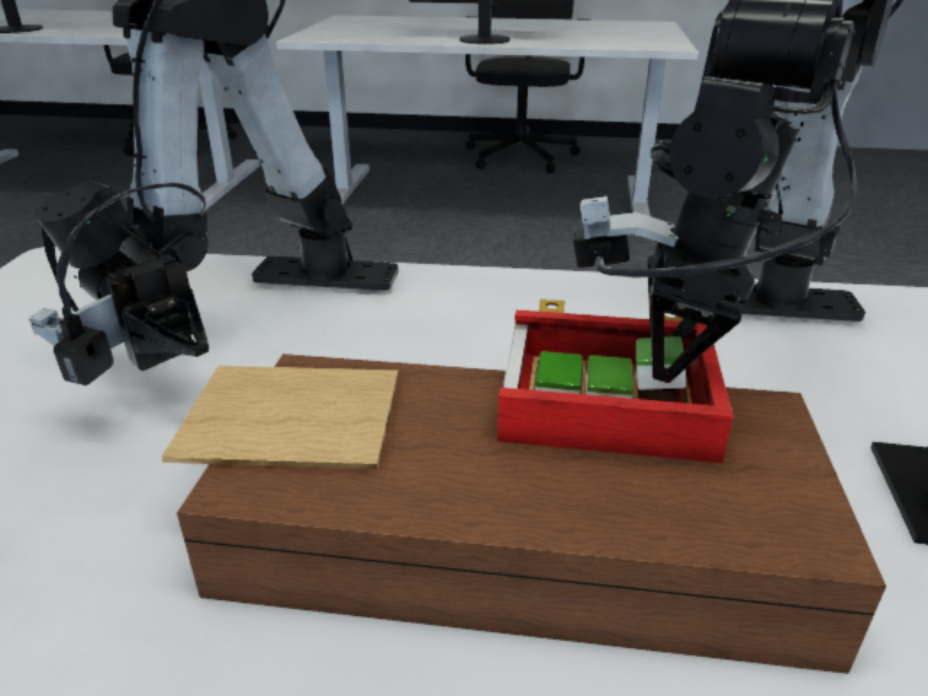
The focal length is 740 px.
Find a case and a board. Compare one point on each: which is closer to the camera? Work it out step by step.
Case: at (741, 582), depth ~ 48.5 cm
Board: at (337, 405), depth ~ 62.9 cm
Comparison: 48.5 < 62.9
Answer: case
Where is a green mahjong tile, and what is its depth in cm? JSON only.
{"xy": [645, 363], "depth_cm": 58.7}
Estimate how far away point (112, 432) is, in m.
0.753
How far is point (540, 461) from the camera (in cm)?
57.4
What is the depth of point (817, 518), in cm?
52.2
